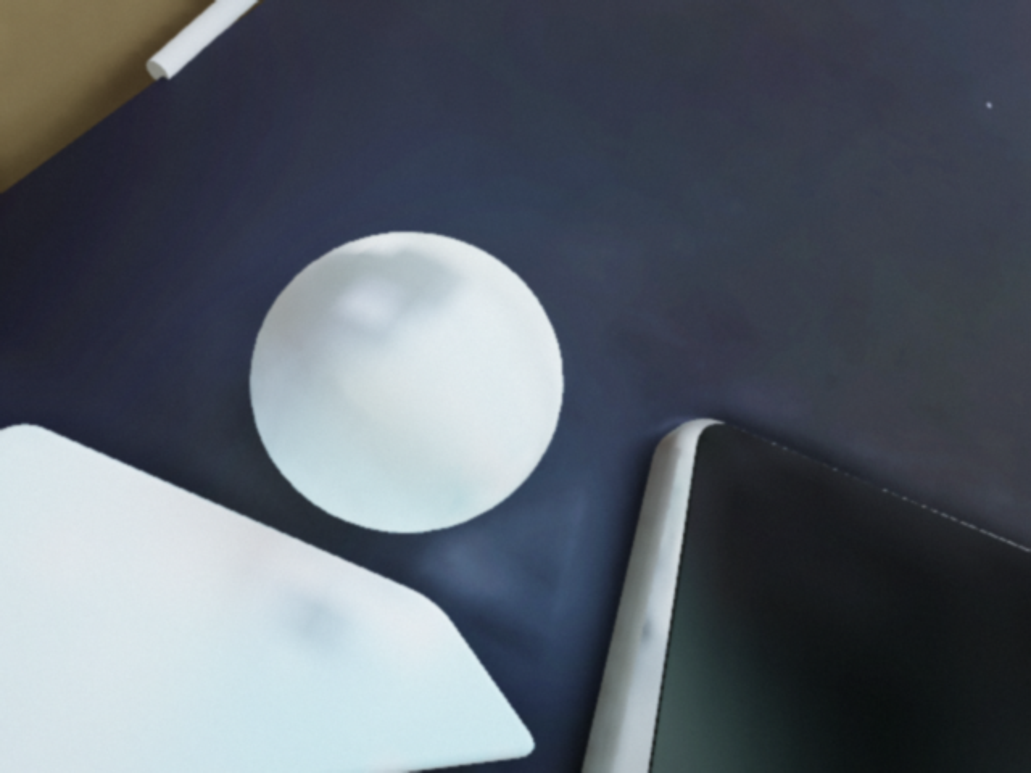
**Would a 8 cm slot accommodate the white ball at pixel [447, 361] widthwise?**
yes

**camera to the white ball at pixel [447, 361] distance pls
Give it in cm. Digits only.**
15.6

